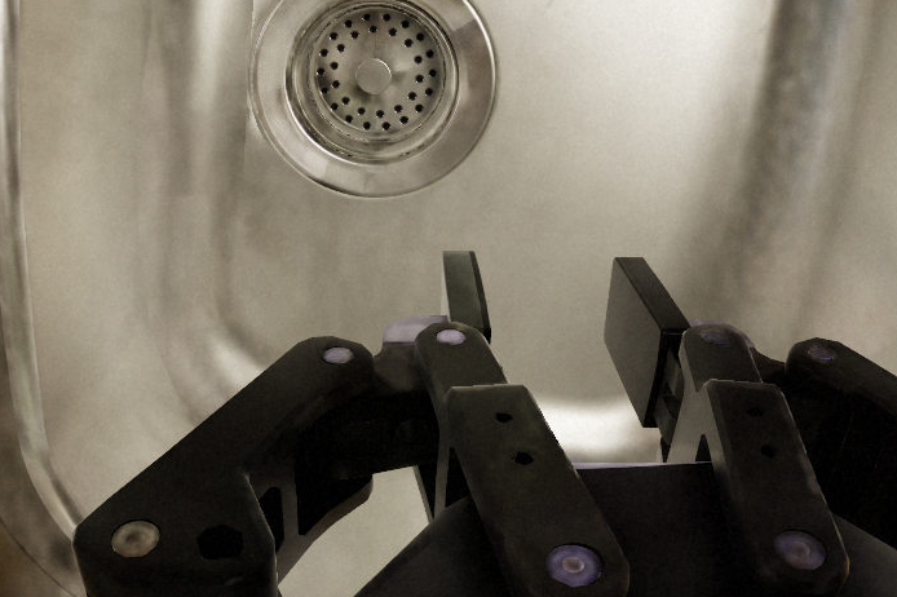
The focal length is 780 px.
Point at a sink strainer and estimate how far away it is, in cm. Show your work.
Pixel: (371, 104)
Edges: (292, 77), (457, 77)
Size in pixels = 457 − 292 = 165 px
Actual size ≈ 8.0 cm
Distance from the camera = focal length × actual size / size in pixels = 780 × 8.0 / 165 = 37.8 cm
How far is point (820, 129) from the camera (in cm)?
32.2
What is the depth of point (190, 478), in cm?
9.1
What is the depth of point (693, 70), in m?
0.341
